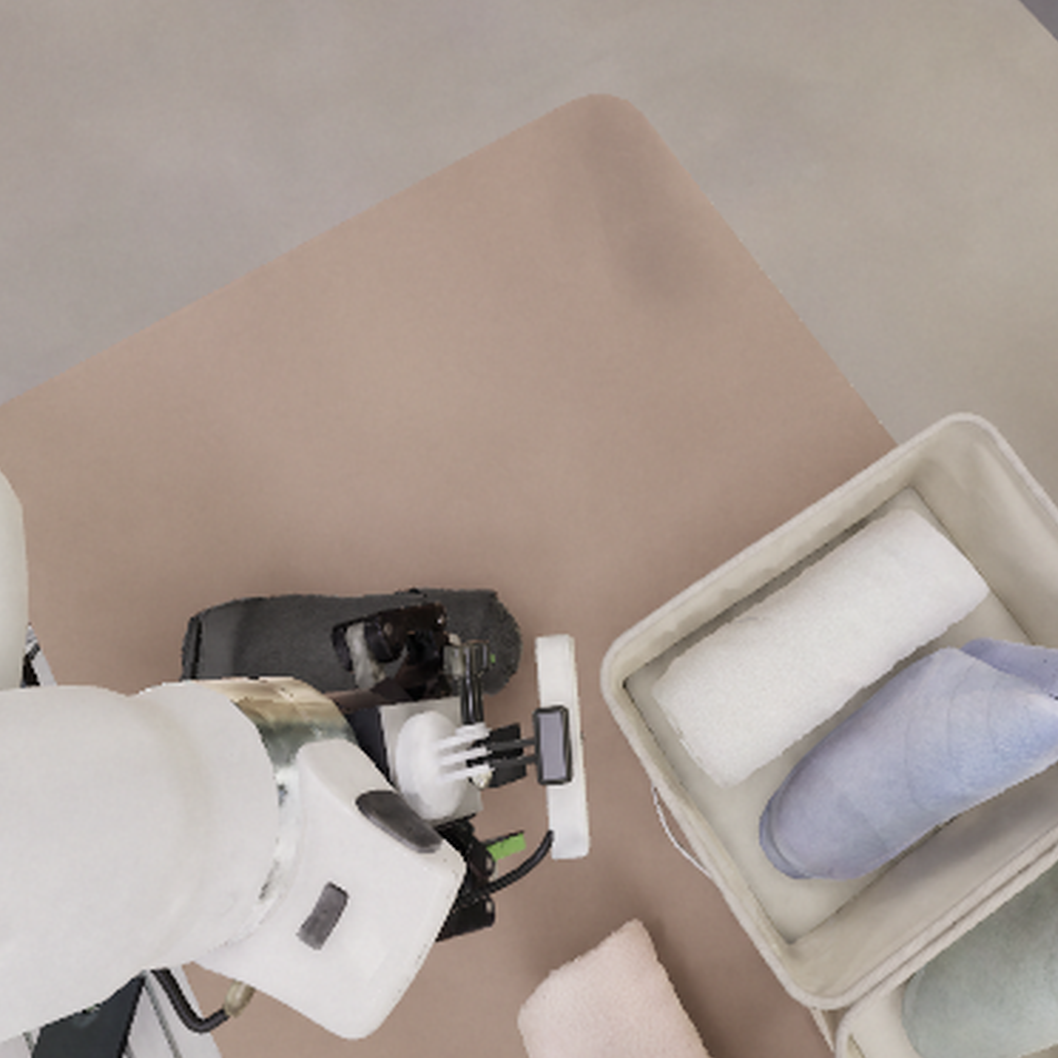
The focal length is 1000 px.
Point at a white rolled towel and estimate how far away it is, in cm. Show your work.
Location: (806, 632)
Edges: (679, 741), (949, 543)
Apparent size = sqrt((949 - 679)^2 + (741 - 543)^2) = 335 px
Physical size ≈ 21.1 cm
Depth = focal length * physical size / apparent size = 1000 * 21.1 / 335 = 63.0 cm
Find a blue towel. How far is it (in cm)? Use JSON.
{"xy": [860, 809], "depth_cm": 60.2}
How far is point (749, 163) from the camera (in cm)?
187.3
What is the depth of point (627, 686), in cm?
69.3
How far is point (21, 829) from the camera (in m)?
0.243
